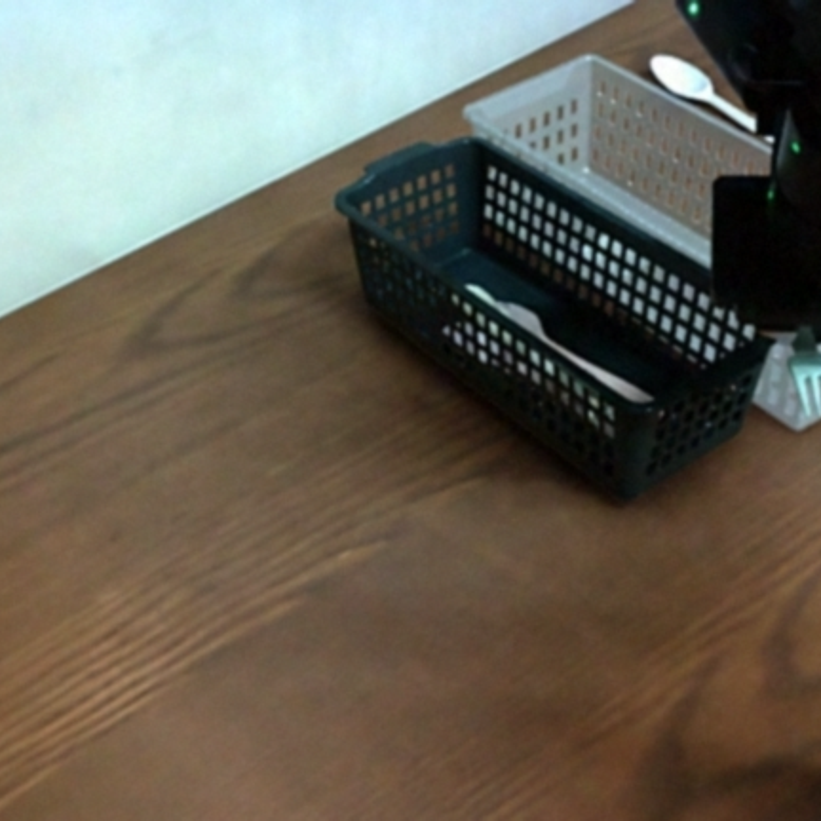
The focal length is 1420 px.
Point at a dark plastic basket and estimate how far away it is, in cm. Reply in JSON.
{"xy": [639, 445], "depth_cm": 78.3}
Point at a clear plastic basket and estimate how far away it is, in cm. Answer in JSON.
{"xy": [498, 107], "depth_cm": 101.8}
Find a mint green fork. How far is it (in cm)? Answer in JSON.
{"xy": [801, 365], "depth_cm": 69.8}
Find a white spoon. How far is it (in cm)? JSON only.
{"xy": [662, 67], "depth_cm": 119.8}
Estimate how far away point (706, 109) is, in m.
1.166
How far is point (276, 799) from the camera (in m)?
0.688
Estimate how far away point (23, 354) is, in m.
0.969
